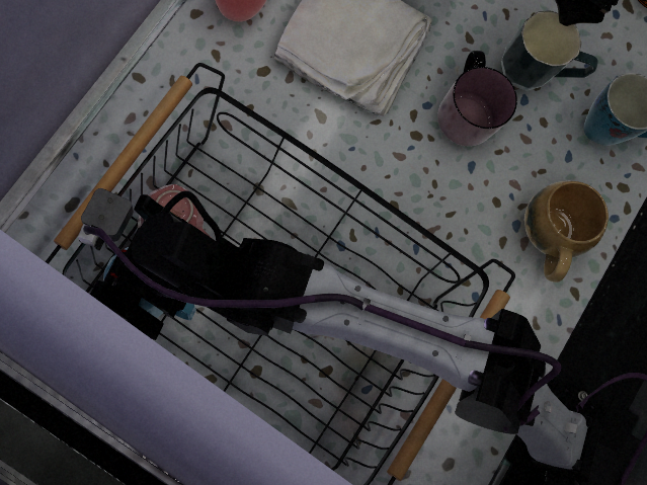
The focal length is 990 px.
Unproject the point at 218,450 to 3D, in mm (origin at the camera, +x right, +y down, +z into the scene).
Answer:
(-55, 108, 516)

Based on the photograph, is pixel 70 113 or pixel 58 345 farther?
pixel 70 113

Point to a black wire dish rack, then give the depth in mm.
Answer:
(147, 129), 1129 mm

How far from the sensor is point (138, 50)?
1.382 metres

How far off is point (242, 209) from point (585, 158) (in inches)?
19.97

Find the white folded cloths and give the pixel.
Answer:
(337, 15)

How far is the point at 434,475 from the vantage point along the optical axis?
1298 mm

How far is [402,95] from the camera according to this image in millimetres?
1421

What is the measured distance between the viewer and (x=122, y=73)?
1.369 meters

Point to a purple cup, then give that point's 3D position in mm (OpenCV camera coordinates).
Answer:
[469,100], at (207, -203, 1431)

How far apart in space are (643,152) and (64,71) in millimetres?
829

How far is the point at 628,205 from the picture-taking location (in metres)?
1.444

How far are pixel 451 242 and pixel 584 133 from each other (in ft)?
0.876

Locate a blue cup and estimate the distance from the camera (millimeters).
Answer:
(611, 117), 1364 millimeters

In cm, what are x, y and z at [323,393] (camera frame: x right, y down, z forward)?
(0.0, 19.5, 129.6)

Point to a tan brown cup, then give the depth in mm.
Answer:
[570, 230], 1408 mm

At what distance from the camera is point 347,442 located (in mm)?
1287

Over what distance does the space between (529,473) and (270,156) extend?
536mm

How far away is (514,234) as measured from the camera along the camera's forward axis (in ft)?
4.595

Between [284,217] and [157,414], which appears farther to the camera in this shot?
[284,217]

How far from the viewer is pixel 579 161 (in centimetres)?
144.7

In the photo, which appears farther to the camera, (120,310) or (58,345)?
(120,310)
